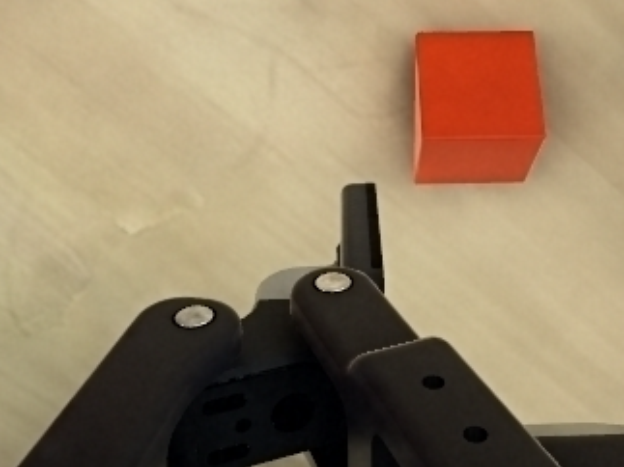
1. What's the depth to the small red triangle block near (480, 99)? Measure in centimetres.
I'd estimate 20.8 centimeters.
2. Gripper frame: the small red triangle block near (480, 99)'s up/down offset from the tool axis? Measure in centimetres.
You need 0.9 centimeters up.
